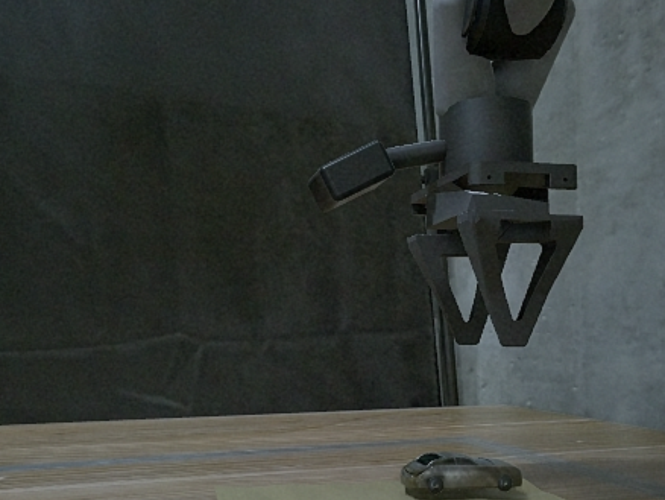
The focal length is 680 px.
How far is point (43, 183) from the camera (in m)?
0.811
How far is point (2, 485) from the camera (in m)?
0.465
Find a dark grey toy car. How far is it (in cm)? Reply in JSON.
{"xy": [453, 465], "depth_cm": 40.7}
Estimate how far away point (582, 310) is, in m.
0.833
